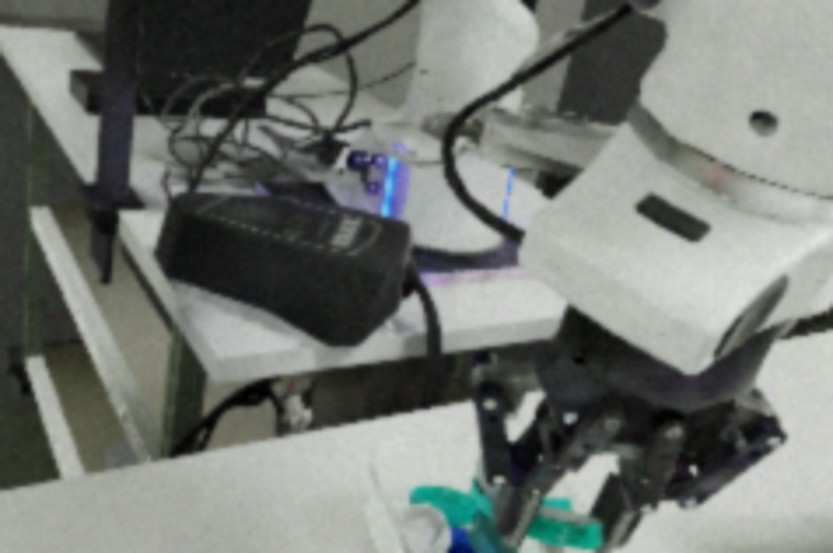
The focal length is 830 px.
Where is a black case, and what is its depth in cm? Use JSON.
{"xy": [246, 243], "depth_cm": 67.0}
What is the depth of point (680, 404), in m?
0.300
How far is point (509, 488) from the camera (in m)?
0.383
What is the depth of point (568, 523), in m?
0.382
